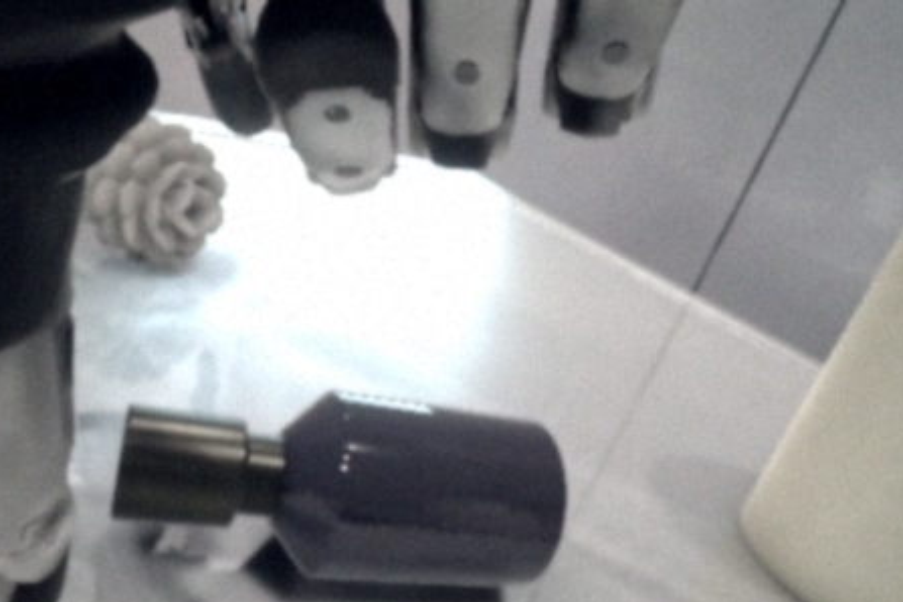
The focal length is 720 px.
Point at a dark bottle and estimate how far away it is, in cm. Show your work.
Position in the image: (479, 499)
Edges: (119, 453), (565, 519)
Size in the image = √((565 - 119)² + (519 - 453)²) = 451 px
Physical size ≈ 9.5 cm
Distance from the camera = focal length × physical size / size in the image = 720 × 9.5 / 451 = 15.2 cm
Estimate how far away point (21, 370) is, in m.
0.051
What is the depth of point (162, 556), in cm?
15.7
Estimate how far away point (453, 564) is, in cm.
15.9
